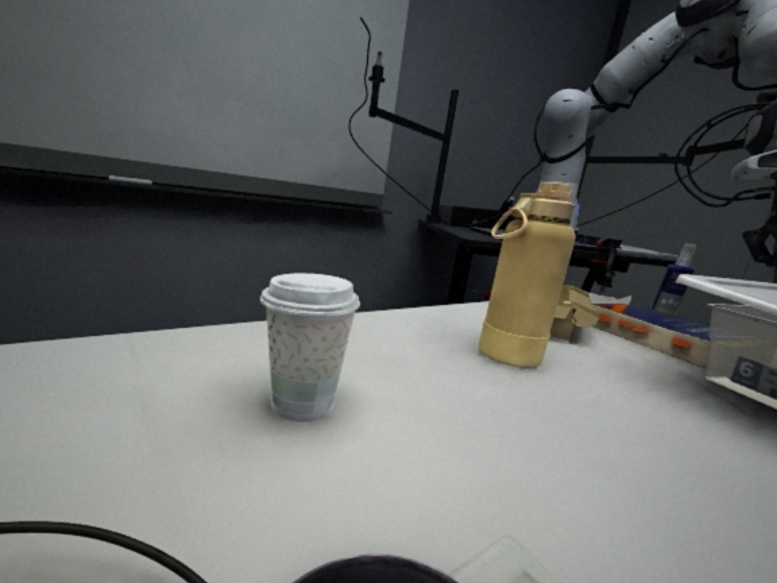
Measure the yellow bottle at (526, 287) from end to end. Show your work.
True size ≈ 21.1 cm
Endpoints: (507, 364), (544, 216)
Size in the image = √((544 − 507)² + (364 − 216)²) = 153 px
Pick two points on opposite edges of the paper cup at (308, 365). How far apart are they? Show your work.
True size ≈ 6.7 cm
Endpoints: (270, 363), (342, 368)
Size in the image = √((342 − 270)² + (368 − 363)²) = 72 px
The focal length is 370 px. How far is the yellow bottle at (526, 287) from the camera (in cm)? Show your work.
Distance from the camera = focal length × true size / size in the image = 370 × 21.1 / 153 = 51.0 cm
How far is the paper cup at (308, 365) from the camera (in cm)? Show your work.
Distance from the camera = focal length × true size / size in the image = 370 × 6.7 / 72 = 34.4 cm
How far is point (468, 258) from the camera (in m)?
2.051
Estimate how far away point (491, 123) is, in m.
2.114
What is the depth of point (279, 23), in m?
1.348
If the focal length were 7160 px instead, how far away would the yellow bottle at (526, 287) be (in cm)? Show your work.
Distance from the camera = focal length × true size / size in the image = 7160 × 21.1 / 153 = 987.4 cm
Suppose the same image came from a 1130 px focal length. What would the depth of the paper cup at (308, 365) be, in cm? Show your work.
Distance from the camera = focal length × true size / size in the image = 1130 × 6.7 / 72 = 105.2 cm
